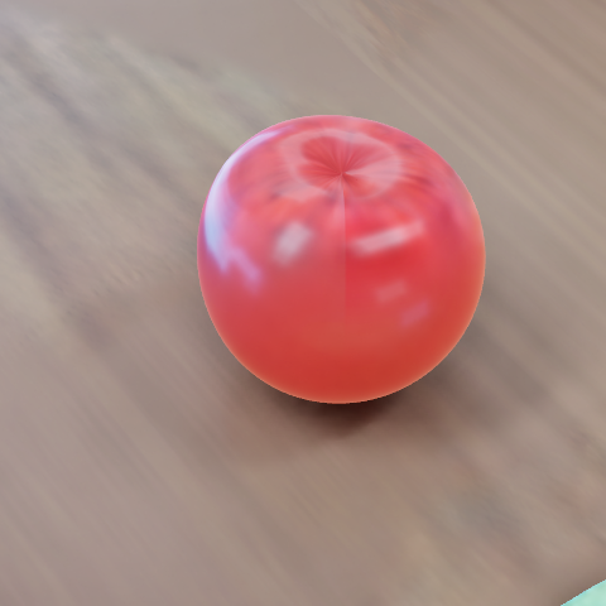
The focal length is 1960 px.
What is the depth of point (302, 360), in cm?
29.9
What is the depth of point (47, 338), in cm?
33.5
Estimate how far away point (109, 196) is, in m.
0.36
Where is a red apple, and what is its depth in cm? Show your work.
Location: (326, 273)
Opposite edges: (196, 258), (484, 258)
Size in pixels = 484 - 196 = 288 px
True size: about 4.4 cm
Distance = focal length * true size / size in pixels = 1960 * 4.4 / 288 = 29.9 cm
